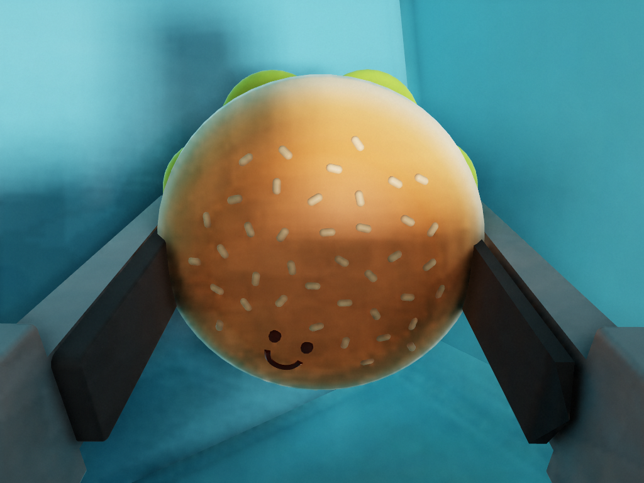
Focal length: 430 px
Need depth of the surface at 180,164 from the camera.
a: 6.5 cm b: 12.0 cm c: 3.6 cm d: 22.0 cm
a

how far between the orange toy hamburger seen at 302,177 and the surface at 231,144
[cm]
1.1 cm.

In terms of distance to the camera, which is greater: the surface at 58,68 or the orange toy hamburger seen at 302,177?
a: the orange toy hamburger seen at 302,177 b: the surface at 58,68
b

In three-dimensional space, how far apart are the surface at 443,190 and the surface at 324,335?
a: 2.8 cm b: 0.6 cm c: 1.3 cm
a

